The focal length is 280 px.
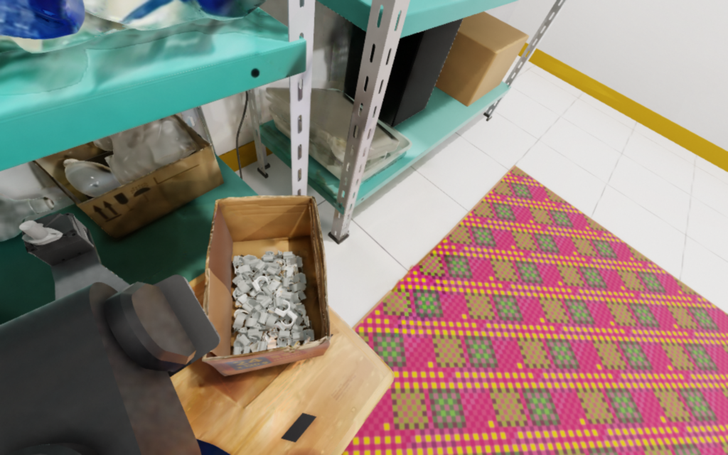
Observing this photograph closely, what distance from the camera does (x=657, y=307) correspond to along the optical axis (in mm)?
1022

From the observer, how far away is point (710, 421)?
821mm

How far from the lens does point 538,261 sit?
103.0 cm

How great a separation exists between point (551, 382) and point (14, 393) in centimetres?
103.2

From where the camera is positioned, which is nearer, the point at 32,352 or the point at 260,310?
the point at 32,352

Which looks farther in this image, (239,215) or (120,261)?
(120,261)

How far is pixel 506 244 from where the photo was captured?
1.045 meters

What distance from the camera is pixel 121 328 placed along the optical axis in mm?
118

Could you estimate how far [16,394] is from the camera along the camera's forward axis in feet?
0.306

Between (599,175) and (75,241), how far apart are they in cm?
192.2

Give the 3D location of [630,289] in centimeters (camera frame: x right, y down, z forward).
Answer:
(100.6, 23.5, 104.3)

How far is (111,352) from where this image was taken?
10.8 cm

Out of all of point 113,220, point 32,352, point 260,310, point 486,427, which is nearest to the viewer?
point 32,352

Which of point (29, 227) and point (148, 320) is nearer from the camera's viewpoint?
point (148, 320)

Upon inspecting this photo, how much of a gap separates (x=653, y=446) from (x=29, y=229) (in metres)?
1.296

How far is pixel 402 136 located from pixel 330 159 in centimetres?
30.4

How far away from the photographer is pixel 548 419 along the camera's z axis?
0.735 m

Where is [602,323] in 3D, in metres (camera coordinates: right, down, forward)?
(0.808, 0.326, 0.935)

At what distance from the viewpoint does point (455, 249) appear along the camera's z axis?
984mm

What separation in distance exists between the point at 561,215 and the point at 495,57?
27.80 inches

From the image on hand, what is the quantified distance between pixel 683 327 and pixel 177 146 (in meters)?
1.706

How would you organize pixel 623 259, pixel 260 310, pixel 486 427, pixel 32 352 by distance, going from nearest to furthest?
pixel 32 352
pixel 260 310
pixel 486 427
pixel 623 259

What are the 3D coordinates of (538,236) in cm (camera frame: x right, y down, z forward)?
(69.6, 3.5, 110.1)
